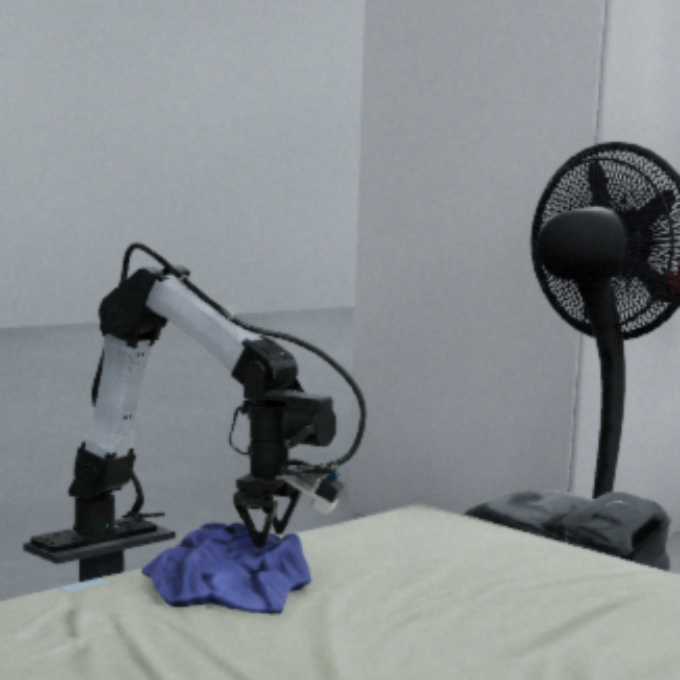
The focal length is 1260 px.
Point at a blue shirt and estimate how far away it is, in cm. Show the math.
Position in the image: (274, 574)
Endpoints: (152, 559), (310, 573)
Size in pixels = √((310 − 152)² + (573 − 559)²) = 159 px
Real size ≈ 23.3 cm
Depth = focal length × real size ÷ size in pixels = 1260 × 23.3 ÷ 159 = 184.6 cm
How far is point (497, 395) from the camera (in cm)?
374.8
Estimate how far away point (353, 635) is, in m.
1.702
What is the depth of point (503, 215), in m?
3.640
